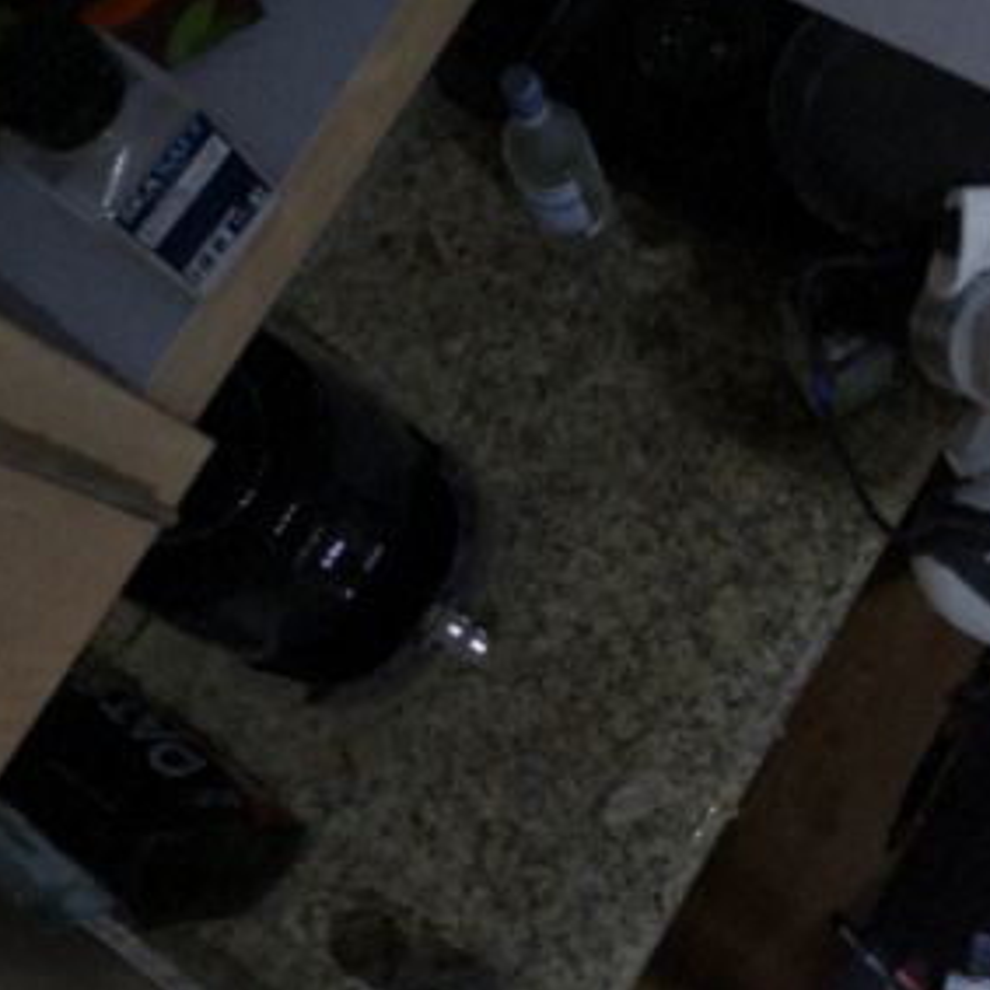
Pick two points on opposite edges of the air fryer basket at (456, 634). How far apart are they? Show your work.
Physical span ≈ 20.8 cm
Opposite edges: (355, 717), (500, 518)
Span in the image = √((500 − 355)² + (717 − 518)²) = 246 px
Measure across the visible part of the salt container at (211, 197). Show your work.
Physical span ≈ 7.6 cm
Opposite edges: (94, 228), (199, 94)
Span in the image = √((199 − 94)² + (228 − 94)²) = 170 px
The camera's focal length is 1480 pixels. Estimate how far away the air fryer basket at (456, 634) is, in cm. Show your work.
Depth = focal length × physical span / span in the image = 1480 × 20.8 / 246 = 125.1 cm
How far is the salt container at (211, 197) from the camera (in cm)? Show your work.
Depth = focal length × physical span / span in the image = 1480 × 7.6 / 170 = 66.2 cm
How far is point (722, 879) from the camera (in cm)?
213.8
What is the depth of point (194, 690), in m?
1.397
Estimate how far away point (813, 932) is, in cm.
209.8
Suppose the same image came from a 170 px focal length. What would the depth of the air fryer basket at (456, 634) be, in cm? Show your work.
Depth = focal length × physical span / span in the image = 170 × 20.8 / 246 = 14.4 cm
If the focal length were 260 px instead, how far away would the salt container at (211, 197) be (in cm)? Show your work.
Depth = focal length × physical span / span in the image = 260 × 7.6 / 170 = 11.6 cm
